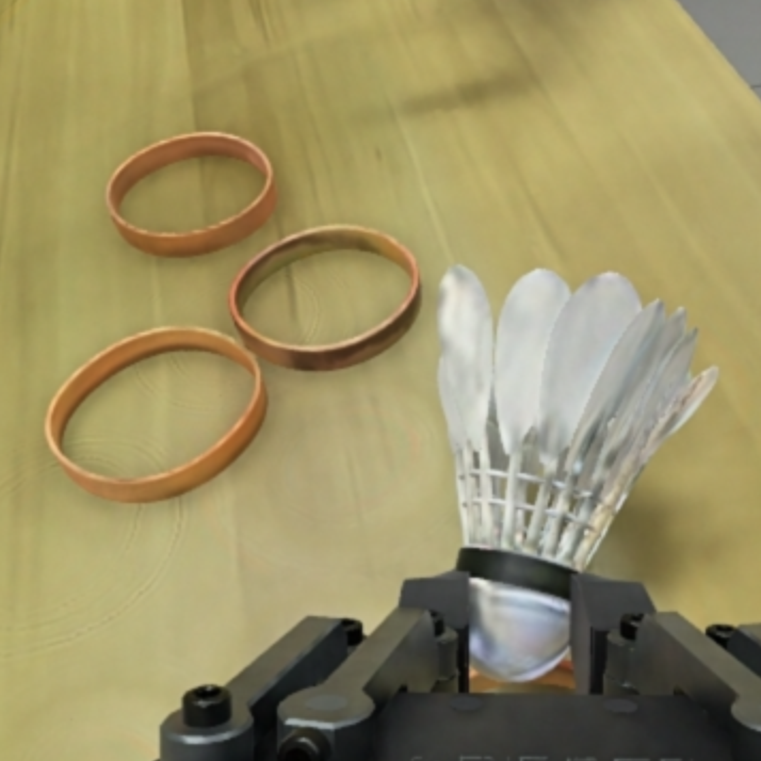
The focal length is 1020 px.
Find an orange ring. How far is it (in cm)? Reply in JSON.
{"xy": [126, 352], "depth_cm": 35.4}
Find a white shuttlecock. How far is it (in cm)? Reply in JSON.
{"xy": [597, 361], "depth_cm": 20.6}
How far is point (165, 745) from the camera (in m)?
0.109
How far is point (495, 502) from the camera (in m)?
0.209
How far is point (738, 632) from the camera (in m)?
0.144
